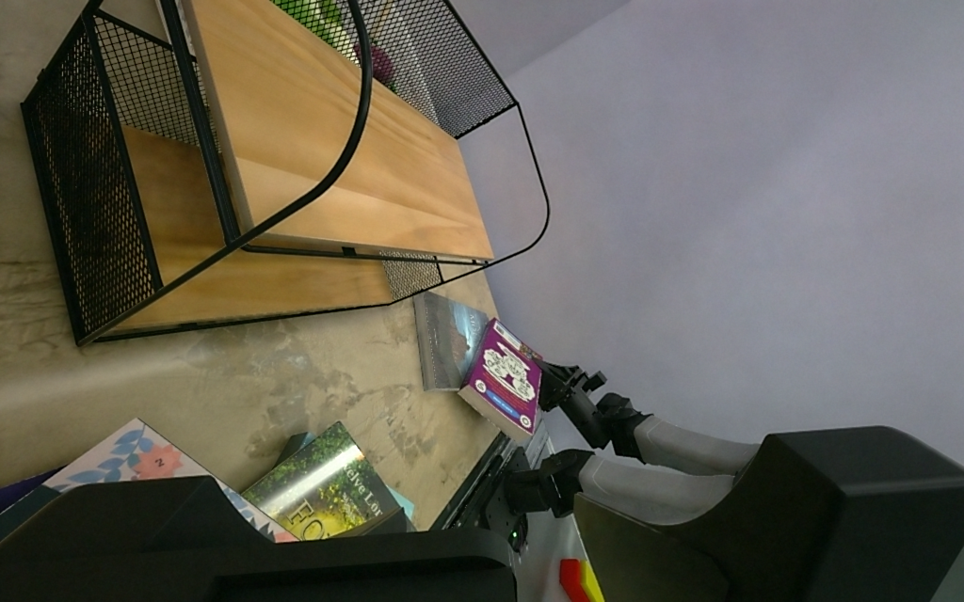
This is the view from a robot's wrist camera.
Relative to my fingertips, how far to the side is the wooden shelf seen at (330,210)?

left by 8.4 centimetres

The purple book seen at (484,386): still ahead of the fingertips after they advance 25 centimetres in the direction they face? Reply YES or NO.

YES

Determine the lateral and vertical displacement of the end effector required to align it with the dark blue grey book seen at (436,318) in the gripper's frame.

left by 5.5 centimetres, down by 8.4 centimetres

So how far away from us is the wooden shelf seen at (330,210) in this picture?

20.2 centimetres

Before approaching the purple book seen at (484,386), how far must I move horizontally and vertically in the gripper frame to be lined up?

right by 1.7 centimetres, down by 18.2 centimetres

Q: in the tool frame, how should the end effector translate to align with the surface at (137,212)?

left by 17.4 centimetres, up by 11.0 centimetres

